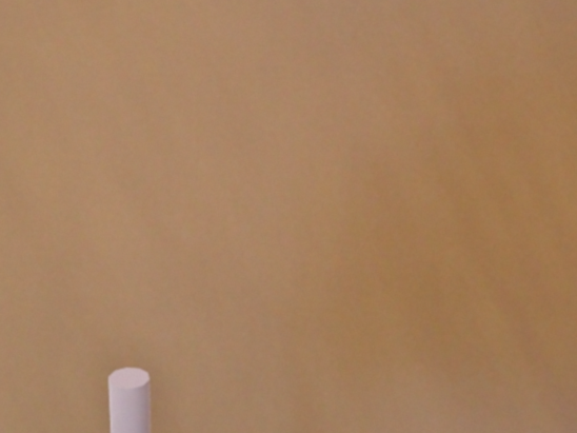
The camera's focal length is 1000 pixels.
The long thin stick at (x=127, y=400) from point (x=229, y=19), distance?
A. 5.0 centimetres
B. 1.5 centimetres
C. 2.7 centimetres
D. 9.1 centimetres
A
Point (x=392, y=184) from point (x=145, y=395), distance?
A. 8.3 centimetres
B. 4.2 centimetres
B
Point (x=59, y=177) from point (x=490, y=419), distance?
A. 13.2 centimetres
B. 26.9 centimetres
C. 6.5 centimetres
C
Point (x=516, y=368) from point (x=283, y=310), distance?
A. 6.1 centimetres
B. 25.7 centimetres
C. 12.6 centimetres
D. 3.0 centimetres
D
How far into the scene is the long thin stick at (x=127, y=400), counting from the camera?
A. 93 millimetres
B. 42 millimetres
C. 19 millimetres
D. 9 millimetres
A
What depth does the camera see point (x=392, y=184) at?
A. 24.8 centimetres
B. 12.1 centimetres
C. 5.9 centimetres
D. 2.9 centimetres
B
